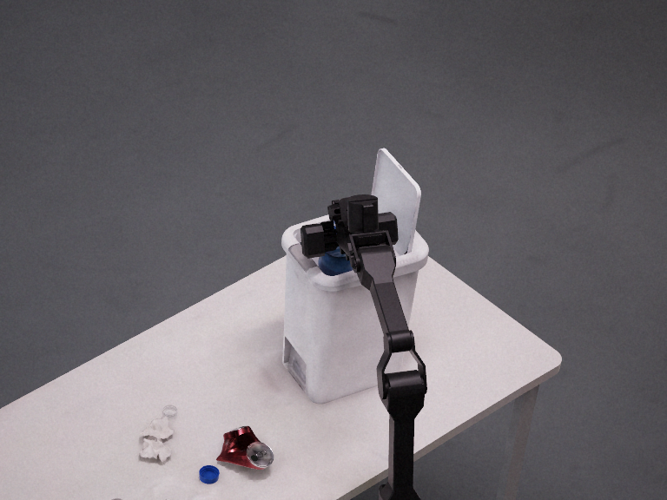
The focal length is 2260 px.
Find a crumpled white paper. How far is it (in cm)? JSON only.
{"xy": [157, 434], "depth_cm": 444.0}
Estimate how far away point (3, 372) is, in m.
5.663
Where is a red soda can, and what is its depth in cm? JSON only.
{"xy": [233, 451], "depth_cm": 441.1}
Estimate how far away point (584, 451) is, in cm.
559.7
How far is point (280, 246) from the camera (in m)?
6.128
